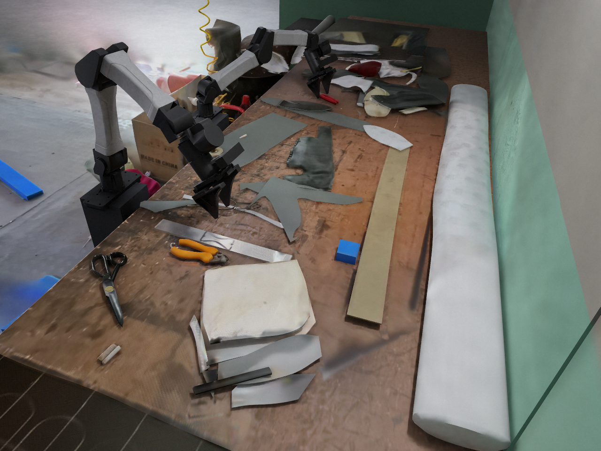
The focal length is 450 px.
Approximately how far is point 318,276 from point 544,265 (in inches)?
20.02

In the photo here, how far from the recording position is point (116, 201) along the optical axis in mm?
1342

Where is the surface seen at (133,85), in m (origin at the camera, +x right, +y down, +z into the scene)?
(-0.399, -0.335, 1.074)

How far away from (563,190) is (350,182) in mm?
760

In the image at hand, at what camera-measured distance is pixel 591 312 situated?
57.5 cm

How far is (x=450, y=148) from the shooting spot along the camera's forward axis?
1.59 meters

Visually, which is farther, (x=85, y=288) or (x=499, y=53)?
(x=499, y=53)

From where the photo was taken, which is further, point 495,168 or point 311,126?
point 311,126

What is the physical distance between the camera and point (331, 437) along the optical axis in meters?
0.79

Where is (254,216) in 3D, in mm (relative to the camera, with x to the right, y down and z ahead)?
(-134, -27, 1312)

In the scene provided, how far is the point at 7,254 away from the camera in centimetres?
238.5

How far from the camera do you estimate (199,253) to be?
113.7cm

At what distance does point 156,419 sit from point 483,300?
2.321 feet

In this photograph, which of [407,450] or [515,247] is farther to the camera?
[515,247]

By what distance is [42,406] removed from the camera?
32.03 inches

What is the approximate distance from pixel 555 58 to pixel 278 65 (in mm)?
1844

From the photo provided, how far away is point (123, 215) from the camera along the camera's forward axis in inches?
52.81
